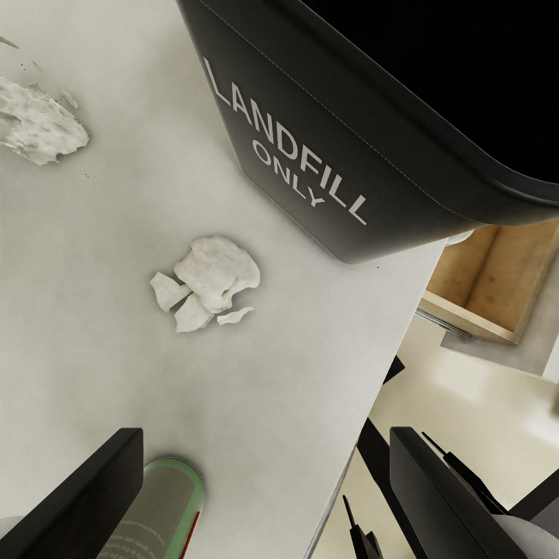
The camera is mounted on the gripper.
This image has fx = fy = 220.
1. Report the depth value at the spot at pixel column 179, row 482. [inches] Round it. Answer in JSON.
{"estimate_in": 7}
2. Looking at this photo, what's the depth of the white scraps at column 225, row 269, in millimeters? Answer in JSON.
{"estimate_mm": 190}
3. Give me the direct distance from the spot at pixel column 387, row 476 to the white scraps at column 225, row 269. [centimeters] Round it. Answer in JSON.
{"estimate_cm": 66}
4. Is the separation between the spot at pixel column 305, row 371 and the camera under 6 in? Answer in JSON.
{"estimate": false}
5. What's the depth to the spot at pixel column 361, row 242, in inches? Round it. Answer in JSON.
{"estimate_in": 5}
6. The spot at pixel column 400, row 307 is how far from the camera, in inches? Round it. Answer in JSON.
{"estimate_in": 8}
